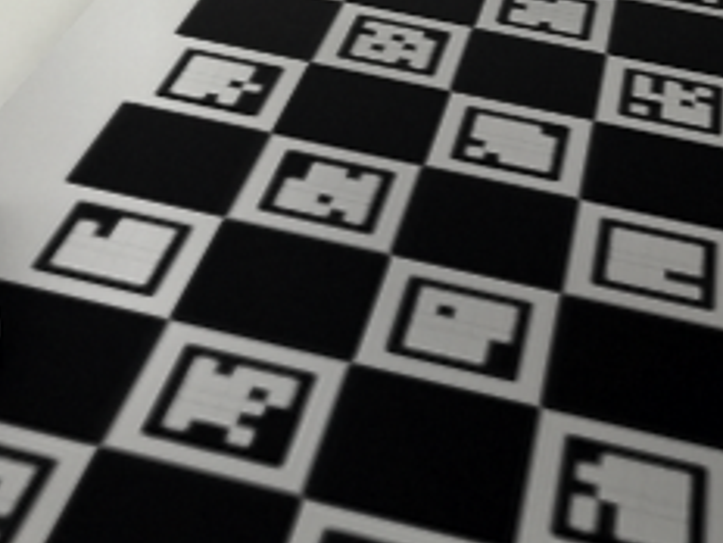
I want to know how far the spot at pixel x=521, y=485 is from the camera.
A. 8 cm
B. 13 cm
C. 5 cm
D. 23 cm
B. 13 cm
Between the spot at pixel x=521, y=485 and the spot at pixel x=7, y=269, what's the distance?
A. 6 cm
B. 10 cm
A. 6 cm
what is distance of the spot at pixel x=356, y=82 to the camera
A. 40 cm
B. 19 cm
B. 19 cm
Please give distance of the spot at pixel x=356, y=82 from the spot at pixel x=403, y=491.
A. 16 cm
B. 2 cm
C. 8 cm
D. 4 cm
C. 8 cm
